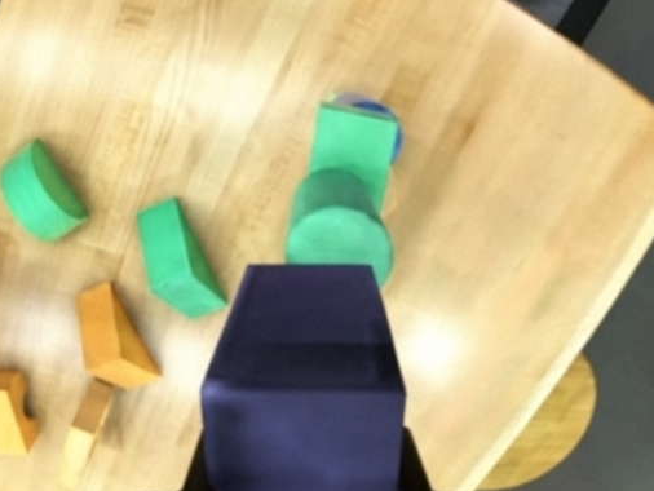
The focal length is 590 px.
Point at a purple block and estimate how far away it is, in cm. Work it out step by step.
Pixel: (316, 433)
Edge pixels: (205, 456), (400, 456)
Size in pixels = 400 - 205 = 195 px
Real size ≈ 3.6 cm
Depth = focal length × real size / size in pixels = 590 × 3.6 / 195 = 10.9 cm
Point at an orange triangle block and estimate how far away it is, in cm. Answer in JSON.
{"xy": [109, 331], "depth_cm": 47.4}
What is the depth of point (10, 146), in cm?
43.7
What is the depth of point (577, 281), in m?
0.493
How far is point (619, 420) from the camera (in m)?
1.758
